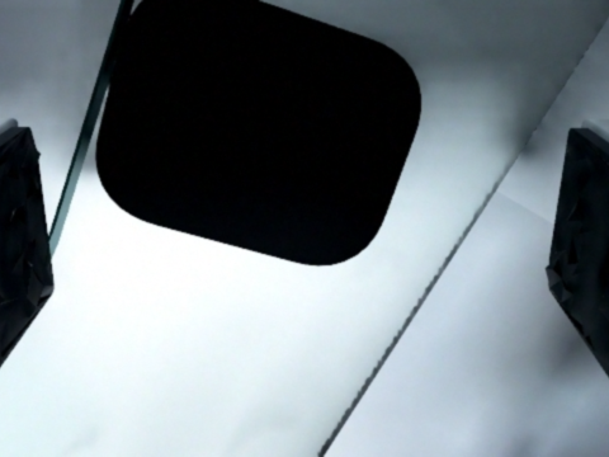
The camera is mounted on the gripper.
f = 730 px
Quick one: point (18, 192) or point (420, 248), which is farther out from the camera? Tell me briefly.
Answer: The farther one is point (420, 248).
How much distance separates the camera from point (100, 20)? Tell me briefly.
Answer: Depth: 11.9 cm.
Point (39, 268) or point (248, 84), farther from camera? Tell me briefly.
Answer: The more distant is point (248, 84).
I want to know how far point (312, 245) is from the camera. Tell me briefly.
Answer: Approximately 13.3 cm.
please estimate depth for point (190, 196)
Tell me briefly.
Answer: The camera is 12.8 cm from point (190, 196).
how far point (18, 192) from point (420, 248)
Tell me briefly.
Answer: The distance is about 7.6 cm.
